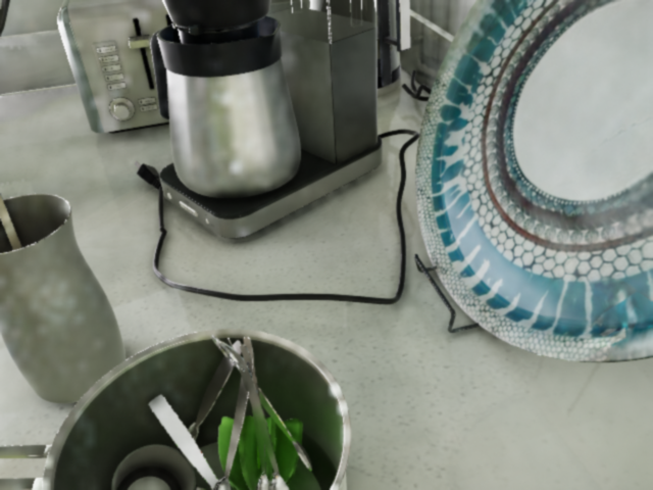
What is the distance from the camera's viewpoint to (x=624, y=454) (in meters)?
0.412

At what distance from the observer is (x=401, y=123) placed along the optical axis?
2.936 ft

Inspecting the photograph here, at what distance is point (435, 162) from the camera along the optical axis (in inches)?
24.96

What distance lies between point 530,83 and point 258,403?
15.47 inches

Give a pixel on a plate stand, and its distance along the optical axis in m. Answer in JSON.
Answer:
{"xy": [417, 261], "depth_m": 0.560}

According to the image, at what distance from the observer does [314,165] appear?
71.5 centimetres

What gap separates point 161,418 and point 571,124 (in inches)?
15.97

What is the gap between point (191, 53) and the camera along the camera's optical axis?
1.867 ft

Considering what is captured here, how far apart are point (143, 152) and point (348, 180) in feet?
1.112

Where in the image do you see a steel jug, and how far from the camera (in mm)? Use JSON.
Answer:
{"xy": [213, 96], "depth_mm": 590}

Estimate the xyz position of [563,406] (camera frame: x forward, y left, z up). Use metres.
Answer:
(0.448, -0.188, -0.128)

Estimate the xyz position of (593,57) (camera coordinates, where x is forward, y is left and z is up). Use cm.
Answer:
(48.4, -22.8, 16.0)

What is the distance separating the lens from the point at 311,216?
2.268 feet

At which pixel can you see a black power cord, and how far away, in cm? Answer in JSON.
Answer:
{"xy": [144, 173], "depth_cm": 76.5}

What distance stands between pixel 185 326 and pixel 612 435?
37.8 cm

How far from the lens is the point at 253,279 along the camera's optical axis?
60.0 centimetres

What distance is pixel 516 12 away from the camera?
57.5 cm

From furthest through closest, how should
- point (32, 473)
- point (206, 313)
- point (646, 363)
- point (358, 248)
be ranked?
point (358, 248)
point (206, 313)
point (646, 363)
point (32, 473)

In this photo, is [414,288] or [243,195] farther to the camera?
[243,195]

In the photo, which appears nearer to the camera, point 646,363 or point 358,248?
point 646,363
